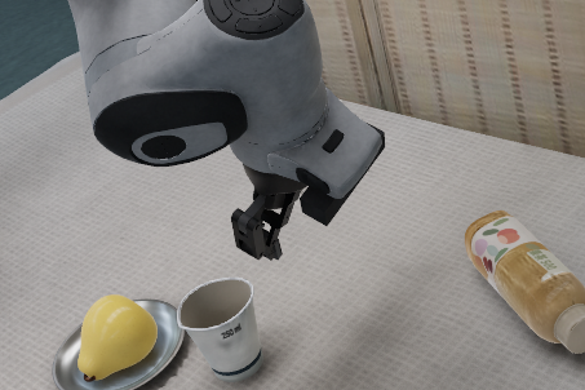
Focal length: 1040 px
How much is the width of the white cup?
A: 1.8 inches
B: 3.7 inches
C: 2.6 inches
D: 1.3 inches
C
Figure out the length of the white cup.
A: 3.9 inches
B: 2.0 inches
A
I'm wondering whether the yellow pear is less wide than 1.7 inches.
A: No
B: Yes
A
